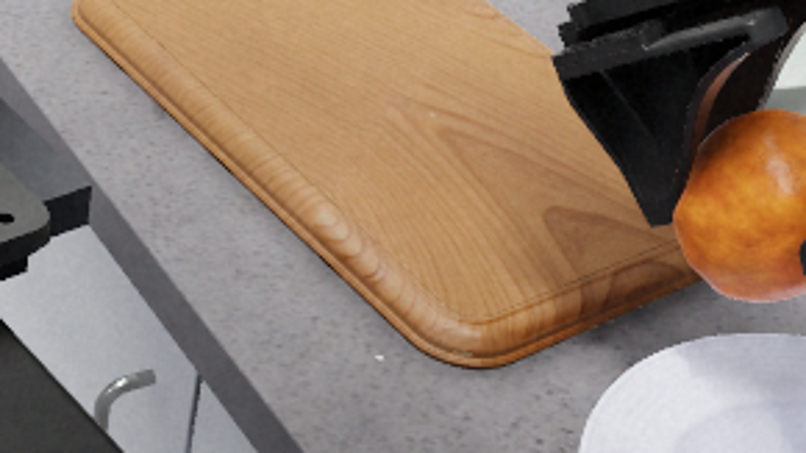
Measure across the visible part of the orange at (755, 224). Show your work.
Real size ≈ 8.0 cm
Endpoints: (734, 299), (787, 111)
Apparent size = √((787 − 734)² + (299 − 111)²) = 195 px
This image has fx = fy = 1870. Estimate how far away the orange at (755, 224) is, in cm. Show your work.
Depth = focal length × real size ÷ apparent size = 1870 × 8.0 ÷ 195 = 76.7 cm
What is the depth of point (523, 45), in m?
1.03
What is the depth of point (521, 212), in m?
0.90
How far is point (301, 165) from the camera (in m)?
0.90
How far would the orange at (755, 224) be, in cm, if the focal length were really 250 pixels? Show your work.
Depth = focal length × real size ÷ apparent size = 250 × 8.0 ÷ 195 = 10.3 cm
